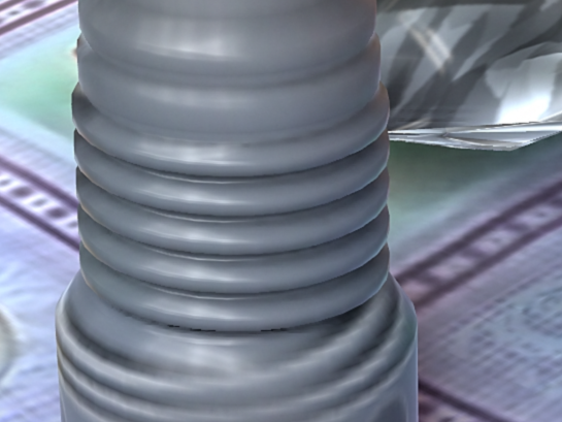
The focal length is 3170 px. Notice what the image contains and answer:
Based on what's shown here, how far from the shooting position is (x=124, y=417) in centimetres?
40.2

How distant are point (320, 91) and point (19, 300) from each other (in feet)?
0.377

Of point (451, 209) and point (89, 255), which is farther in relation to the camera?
point (451, 209)

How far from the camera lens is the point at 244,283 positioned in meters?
0.393

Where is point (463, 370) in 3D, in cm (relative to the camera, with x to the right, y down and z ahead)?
(2.7, 2.3, 46.5)

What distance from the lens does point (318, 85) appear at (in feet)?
1.272

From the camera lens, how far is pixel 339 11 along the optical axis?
389 millimetres

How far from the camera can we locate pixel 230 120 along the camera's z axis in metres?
0.384

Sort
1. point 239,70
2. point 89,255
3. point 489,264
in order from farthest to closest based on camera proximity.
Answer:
point 489,264, point 89,255, point 239,70

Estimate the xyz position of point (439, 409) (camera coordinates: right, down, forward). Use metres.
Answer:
(0.023, 0.029, 0.457)

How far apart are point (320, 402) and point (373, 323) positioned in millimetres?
14

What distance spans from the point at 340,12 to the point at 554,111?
10.1 centimetres

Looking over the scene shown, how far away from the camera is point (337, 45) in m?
0.388

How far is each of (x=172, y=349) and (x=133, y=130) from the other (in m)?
0.029

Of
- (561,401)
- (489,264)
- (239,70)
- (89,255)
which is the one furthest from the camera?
(489,264)

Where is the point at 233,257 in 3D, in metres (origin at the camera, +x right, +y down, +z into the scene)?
(-0.006, 0.006, 0.394)

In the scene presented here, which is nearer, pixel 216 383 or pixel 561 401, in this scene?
pixel 216 383

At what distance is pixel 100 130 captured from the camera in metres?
0.392

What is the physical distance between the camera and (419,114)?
494mm

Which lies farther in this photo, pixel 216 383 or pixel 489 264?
pixel 489 264

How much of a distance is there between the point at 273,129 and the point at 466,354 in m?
0.093

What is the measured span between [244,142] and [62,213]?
0.132m

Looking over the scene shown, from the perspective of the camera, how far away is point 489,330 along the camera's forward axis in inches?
18.66
